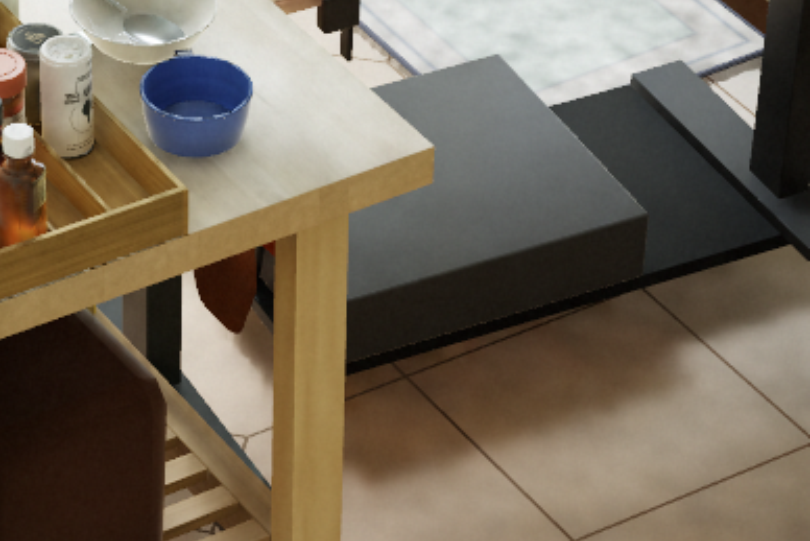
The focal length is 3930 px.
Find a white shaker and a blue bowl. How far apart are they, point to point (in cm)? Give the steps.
White shaker: at (67, 113), depth ≈ 367.7 cm
Blue bowl: at (216, 99), depth ≈ 379.1 cm
Difference across the image ≈ 14.2 cm
Depth difference = 379.1 − 367.7 = 11.4 cm
Distance = √(difference across the image² + depth difference²) = √(14.2² + 11.4²) = 18.2 cm
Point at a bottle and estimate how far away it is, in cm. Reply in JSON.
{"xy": [9, 189], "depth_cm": 351.4}
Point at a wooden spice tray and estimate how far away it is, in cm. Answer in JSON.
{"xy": [115, 216], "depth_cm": 356.7}
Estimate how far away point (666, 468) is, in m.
4.785
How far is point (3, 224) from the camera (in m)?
3.541
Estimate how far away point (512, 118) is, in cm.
504.9
